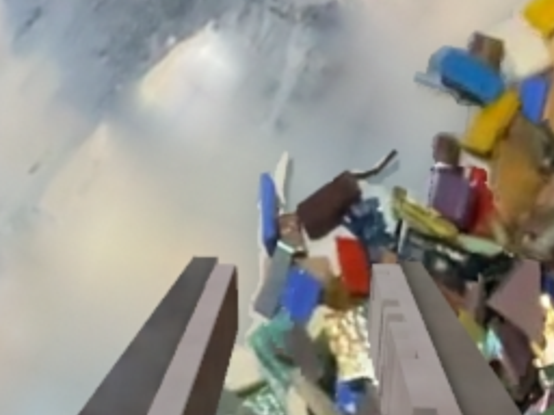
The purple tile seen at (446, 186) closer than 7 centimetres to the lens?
no

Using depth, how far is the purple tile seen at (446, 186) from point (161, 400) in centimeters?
12

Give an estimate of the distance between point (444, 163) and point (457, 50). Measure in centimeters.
3

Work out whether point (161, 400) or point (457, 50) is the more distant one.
point (457, 50)

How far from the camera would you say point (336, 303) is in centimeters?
15

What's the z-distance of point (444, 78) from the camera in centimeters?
16

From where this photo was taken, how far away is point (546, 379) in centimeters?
14

